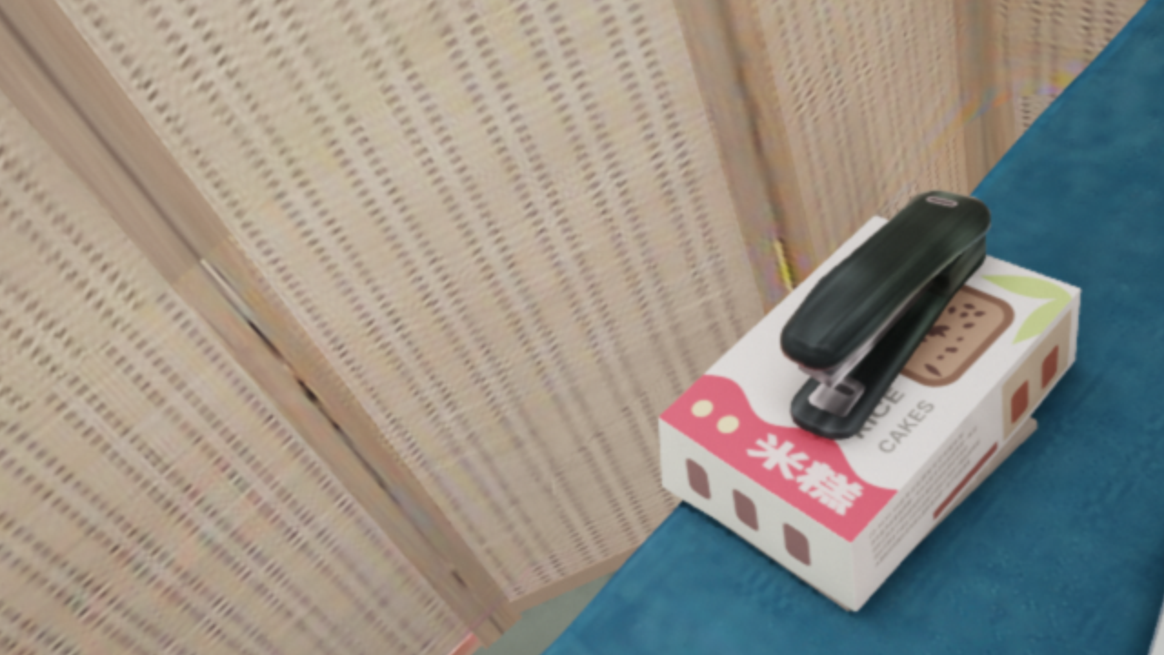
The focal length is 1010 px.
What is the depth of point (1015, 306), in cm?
45.6
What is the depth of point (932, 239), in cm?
44.4
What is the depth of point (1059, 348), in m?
0.464
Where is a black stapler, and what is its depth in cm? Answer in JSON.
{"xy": [859, 324], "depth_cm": 42.4}
